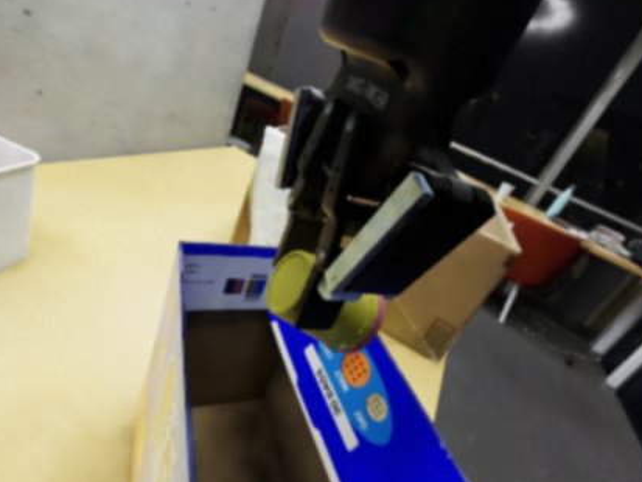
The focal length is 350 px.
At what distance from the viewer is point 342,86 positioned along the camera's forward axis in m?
0.165

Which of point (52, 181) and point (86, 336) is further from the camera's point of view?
point (52, 181)

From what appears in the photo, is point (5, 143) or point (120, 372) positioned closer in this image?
point (120, 372)

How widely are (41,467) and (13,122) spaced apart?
64.1cm

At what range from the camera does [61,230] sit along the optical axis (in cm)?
59.8

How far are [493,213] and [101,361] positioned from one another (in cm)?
48.3

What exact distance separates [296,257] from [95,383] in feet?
1.184

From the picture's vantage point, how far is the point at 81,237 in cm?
60.4

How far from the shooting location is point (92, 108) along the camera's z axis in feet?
2.560

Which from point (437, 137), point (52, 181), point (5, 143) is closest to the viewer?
point (437, 137)

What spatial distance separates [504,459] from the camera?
1517 mm

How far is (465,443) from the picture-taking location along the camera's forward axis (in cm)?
150.8

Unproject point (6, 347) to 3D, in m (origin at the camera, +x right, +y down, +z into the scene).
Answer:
(-0.361, 0.122, 0.408)

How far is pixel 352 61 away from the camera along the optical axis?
0.158 metres

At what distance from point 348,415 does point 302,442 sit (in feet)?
0.422

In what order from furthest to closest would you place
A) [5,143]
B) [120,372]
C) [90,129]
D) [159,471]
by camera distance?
[90,129] > [5,143] > [120,372] > [159,471]

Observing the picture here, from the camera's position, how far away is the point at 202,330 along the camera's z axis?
37.5 centimetres

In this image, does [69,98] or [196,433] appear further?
[69,98]

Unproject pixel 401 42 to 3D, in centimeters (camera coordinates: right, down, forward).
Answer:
(2.6, -6.3, 11.1)

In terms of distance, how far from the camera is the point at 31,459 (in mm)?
335

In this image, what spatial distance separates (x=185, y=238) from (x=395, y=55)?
67.0cm

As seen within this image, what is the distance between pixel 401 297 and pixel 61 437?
505mm

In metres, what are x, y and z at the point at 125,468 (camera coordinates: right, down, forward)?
(-0.193, 0.224, 0.356)
